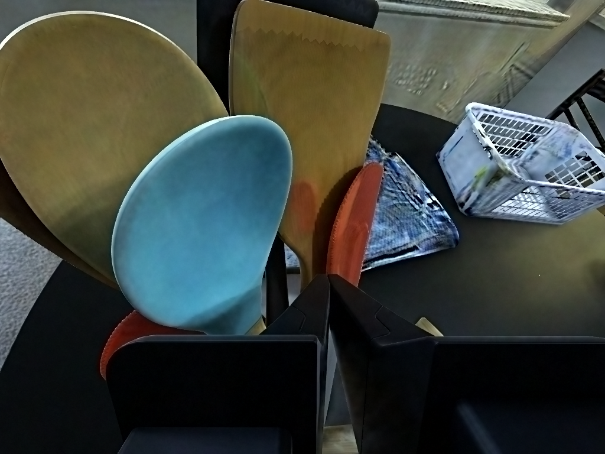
Q: Find the distance between the red orange utensil at pixel (353,227) and the camera.
A: 13.6 centimetres.
Q: How far is the spot at (89,312) from the end effector fingertips?
A: 28.2 centimetres.
Q: Tell me if the tool tip is pointed at the red orange utensil at pixel (353,227) with no more than 1 centimetre of miss. Return a boolean.
A: False
Q: my fingertips and the white plastic basket at pixel (498,197): how far apart?
A: 44.9 centimetres.
Q: Left or right: where is the spot at (353,255) relative to the jaws?
A: Right.
Q: For alignment with the spot at (491,298), would you move the gripper left or right?
A: Right.
